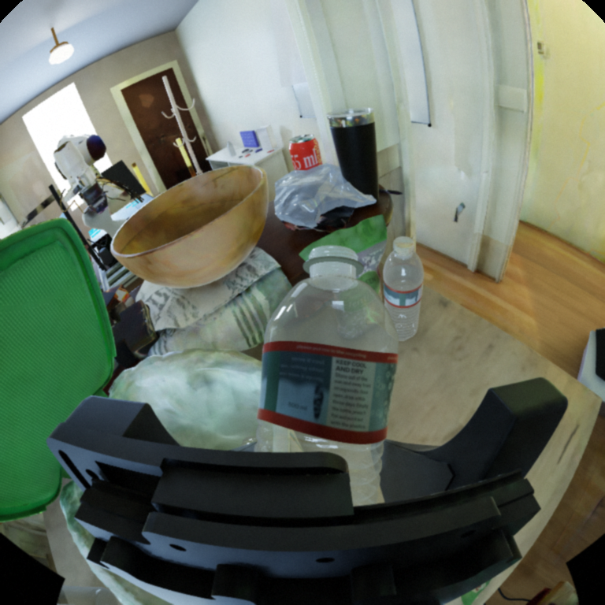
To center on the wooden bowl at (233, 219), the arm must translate left.
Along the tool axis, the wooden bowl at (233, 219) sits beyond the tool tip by 241 mm.
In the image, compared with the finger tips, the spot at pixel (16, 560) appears lower.
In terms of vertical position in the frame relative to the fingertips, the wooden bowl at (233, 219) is further up.
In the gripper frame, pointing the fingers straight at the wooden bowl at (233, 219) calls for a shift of 93 mm to the left and 106 mm up.
